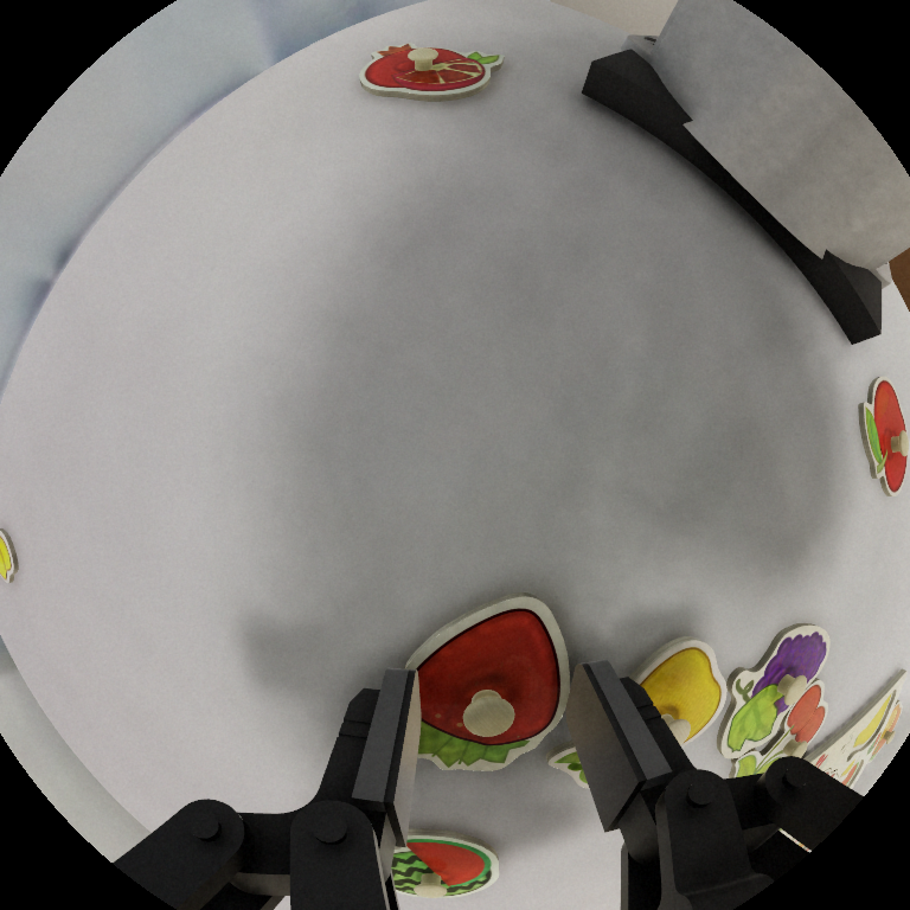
What's the remaining forward stroke to the point at x=94, y=311 in millimetres? Just the number. 41
What forward advance puts the fingertips level with the point at x=350, y=527 in millimetres? Just the number. 26
Measure the sideways offset of the point at x=94, y=311 from the jaws. Measure in millimetres. left 163
Could you tell me the side and height adjustment to line the gripper up with the point at x=350, y=527 in millimetres? left 37 / up 37
you need to point at the point at x=94, y=311 - up or down in your camera picture? up
which way in the cam pic up or down so the jaws face the point at x=487, y=316 up
How far ahead of the fingertips, along the approach axis, is the point at x=487, y=316 in millimetres? Just the number. 38
